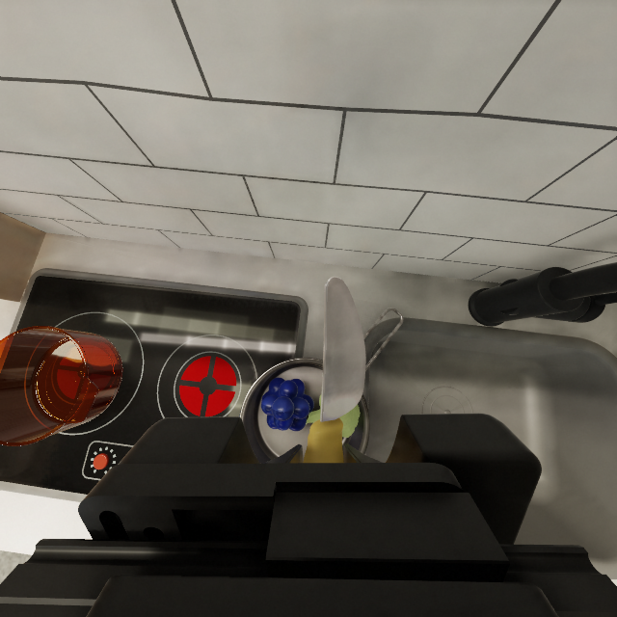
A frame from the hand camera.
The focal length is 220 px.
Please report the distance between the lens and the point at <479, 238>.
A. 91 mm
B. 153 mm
B.
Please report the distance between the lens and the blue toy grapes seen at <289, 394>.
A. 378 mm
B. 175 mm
B.
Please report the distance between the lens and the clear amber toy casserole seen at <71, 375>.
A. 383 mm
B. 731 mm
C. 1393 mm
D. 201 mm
D.
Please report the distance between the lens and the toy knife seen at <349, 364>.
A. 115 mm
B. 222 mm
A.
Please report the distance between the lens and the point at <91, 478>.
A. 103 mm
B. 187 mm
B.
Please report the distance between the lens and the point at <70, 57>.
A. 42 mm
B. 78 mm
B.
